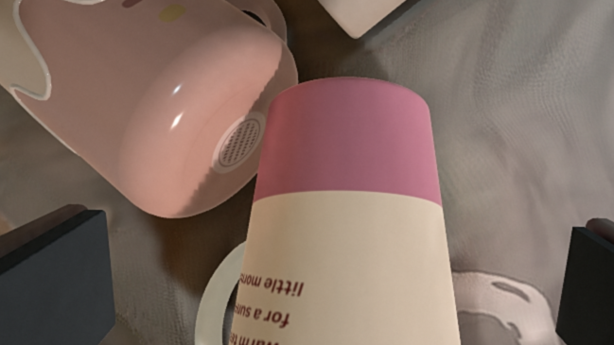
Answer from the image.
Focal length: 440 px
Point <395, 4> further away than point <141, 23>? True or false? True
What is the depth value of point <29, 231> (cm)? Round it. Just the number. 6
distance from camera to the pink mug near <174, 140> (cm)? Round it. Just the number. 14
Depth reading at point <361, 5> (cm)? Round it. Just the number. 15
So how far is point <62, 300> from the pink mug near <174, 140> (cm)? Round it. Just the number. 8
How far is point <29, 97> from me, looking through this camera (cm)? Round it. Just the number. 16
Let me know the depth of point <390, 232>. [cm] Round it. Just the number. 12
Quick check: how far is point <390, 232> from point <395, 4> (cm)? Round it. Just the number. 9
